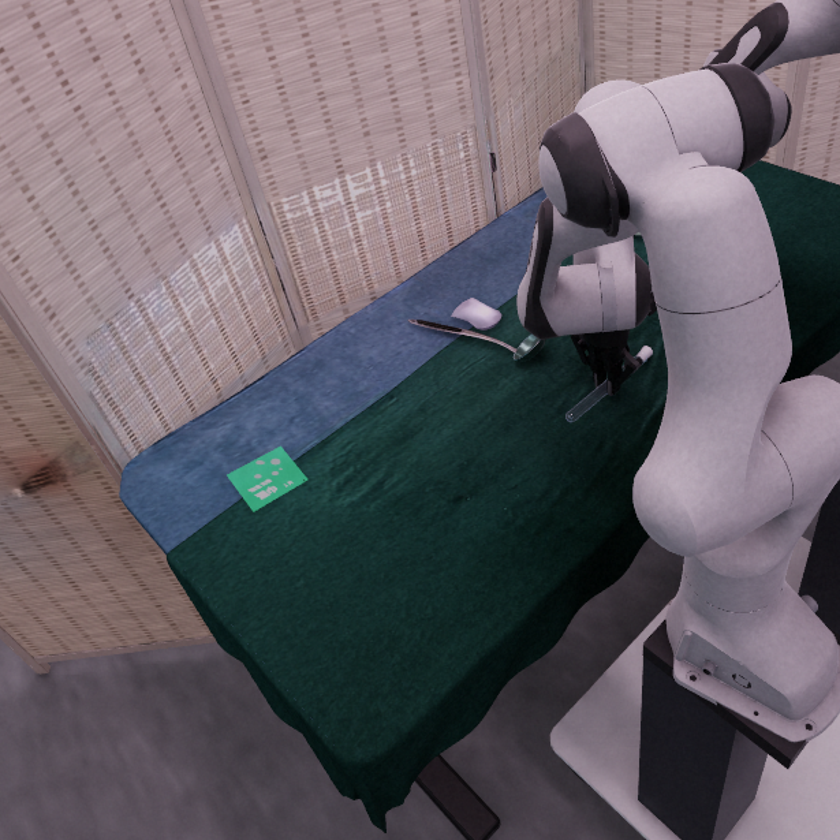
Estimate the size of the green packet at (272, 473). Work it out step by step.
True size: about 9.8 cm
Edges: (240, 493), (293, 462)
Size in pixels = sqrt((293 - 240)^2 + (493 - 462)^2) = 61 px
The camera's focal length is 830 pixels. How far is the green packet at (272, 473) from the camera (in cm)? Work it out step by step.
Distance from the camera = focal length * true size / size in pixels = 830 * 9.8 / 61 = 133.3 cm
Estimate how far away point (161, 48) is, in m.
1.35
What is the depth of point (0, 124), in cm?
114.8
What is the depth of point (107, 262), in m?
1.36
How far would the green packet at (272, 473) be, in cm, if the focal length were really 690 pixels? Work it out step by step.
Distance from the camera = focal length * true size / size in pixels = 690 * 9.8 / 61 = 110.9 cm
